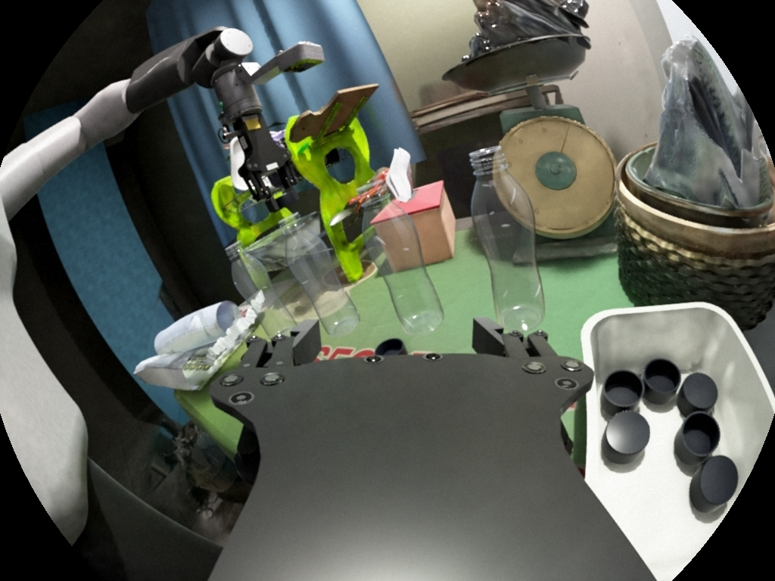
- the plastic bag at (681,172) left/right of gripper: right
- the clear plastic bottle at (312,262) left/right of gripper: left
- the surface at (249,79) left/right of gripper: left
- the surface at (647,231) left/right of gripper: right
